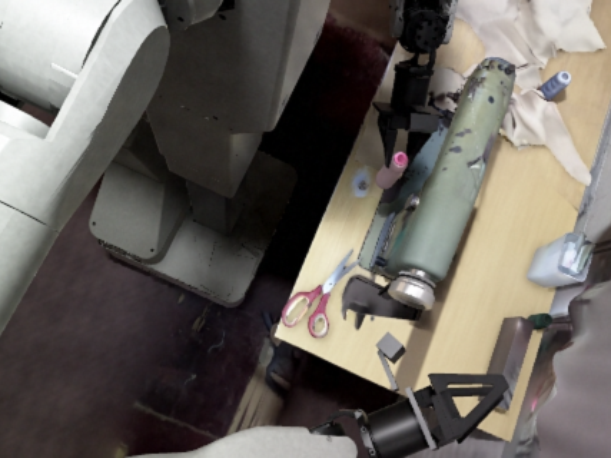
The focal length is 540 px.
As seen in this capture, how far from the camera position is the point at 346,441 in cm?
59.8

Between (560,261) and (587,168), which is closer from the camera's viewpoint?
(560,261)

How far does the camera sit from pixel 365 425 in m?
0.601

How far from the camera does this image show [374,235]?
1.188 meters

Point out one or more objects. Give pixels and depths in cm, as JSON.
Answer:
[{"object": "pink handled scissors", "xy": [341, 271], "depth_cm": 115.0}, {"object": "pink thread spool", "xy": [399, 162], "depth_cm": 89.5}, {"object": "crumpled beige fabric", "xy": [544, 120], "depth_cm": 127.5}, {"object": "blue grey thread cone", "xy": [554, 83], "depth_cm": 123.0}, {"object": "white plastic container", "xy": [547, 256], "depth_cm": 115.9}]

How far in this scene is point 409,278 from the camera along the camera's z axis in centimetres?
96.1

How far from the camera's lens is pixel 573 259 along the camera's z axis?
1067 millimetres

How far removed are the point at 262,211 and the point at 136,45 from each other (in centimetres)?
136.8

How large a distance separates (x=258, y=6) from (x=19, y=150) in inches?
10.00

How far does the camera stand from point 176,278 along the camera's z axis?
166.8 cm

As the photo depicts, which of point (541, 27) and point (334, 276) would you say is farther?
point (541, 27)

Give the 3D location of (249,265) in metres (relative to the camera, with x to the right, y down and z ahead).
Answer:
(-0.176, 0.115, 1.710)

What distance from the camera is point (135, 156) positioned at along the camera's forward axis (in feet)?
4.445

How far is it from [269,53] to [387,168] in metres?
0.409

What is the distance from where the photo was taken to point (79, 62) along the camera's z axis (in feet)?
1.231

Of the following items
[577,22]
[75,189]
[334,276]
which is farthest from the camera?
[577,22]

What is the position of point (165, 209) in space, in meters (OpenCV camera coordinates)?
(-0.397, -0.055, 1.534)

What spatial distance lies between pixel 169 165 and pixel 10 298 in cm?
79.9
